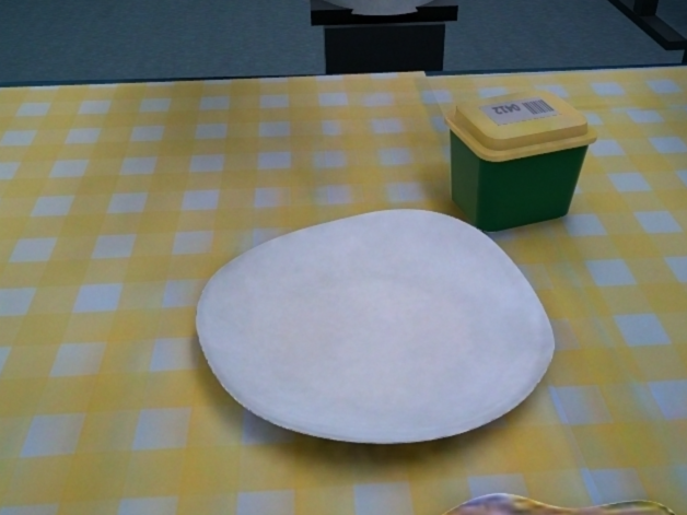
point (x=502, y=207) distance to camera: 20.6 inches
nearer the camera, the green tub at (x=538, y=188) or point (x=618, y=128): The green tub at (x=538, y=188)
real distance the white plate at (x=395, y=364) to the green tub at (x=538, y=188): 6.9 inches
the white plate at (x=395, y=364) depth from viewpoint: 16.9 inches
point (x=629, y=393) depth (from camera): 16.3 inches
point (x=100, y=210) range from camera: 22.3 inches
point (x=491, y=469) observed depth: 14.7 inches
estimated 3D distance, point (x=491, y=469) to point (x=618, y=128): 15.5 inches
